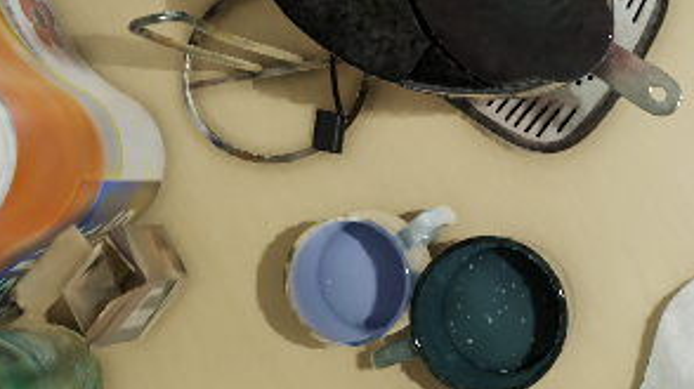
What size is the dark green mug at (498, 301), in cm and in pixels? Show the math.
Actual span ~ 11.4 cm
Endpoints: (446, 386), (535, 243)
Apparent span = sqrt((535 - 446)**2 + (386 - 243)**2) = 168 px
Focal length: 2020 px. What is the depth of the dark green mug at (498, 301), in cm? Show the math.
Depth = focal length * actual span / apparent span = 2020 * 11.4 / 168 = 137.1 cm
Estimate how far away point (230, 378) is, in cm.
142.6
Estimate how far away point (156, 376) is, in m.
1.43
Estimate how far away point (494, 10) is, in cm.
111.2
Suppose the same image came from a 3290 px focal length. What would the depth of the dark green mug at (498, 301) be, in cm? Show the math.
Depth = focal length * actual span / apparent span = 3290 * 11.4 / 168 = 223.2 cm
